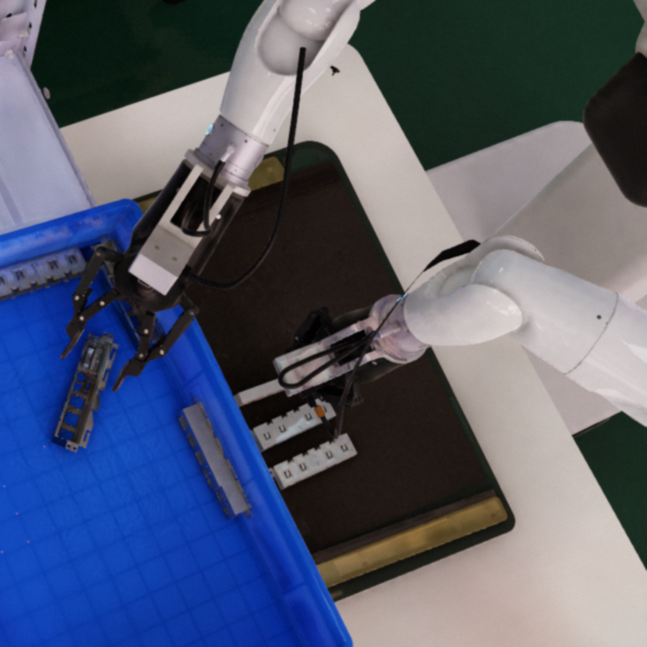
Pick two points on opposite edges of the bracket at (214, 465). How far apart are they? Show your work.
Real size: about 12.6 cm
Edges: (187, 408), (238, 515)
Size in the image = sqrt((238 - 187)^2 + (515 - 408)^2) = 119 px
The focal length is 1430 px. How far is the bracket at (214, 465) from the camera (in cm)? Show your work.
Distance from the camera = focal length * real size / size in the image = 1430 * 12.6 / 119 = 151.4 cm
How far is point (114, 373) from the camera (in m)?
1.531
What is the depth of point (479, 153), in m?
2.632
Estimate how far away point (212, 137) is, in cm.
140.1
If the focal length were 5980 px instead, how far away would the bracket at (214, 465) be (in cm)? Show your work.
Distance from the camera = focal length * real size / size in the image = 5980 * 12.6 / 119 = 633.2 cm
